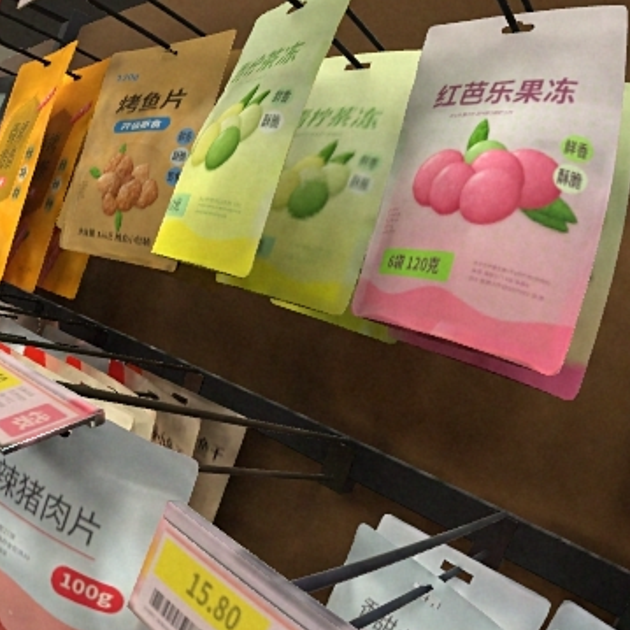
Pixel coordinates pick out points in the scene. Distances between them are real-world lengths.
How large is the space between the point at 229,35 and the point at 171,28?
441mm

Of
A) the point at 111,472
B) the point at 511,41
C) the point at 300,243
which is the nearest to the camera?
the point at 111,472

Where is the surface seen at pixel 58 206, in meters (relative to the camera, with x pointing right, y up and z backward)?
(-0.246, 0.114, -0.499)

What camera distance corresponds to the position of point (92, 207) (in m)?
0.42

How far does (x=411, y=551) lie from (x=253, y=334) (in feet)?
1.21

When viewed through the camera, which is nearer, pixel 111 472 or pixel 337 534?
pixel 111 472

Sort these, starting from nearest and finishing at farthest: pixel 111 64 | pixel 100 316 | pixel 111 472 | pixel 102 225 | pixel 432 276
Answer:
1. pixel 111 472
2. pixel 432 276
3. pixel 102 225
4. pixel 111 64
5. pixel 100 316

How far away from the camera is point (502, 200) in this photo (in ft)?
0.78

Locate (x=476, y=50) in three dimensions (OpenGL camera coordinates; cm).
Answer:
(9.8, 15.2, -29.0)

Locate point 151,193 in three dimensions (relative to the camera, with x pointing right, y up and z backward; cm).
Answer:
(-11.8, 9.3, -39.7)

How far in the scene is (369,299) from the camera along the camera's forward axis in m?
0.29

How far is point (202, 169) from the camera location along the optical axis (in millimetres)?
304

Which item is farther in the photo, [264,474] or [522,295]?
[264,474]

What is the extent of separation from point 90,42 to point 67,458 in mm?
926

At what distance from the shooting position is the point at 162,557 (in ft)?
0.53

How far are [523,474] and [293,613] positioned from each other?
0.31 metres

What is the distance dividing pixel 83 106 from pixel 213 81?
0.686 ft

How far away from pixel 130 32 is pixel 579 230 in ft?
2.76

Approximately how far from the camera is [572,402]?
1.254ft

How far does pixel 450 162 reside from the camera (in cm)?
26.6

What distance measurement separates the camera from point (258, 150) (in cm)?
27.9

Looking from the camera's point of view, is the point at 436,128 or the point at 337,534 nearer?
the point at 436,128

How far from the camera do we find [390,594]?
10.67 inches
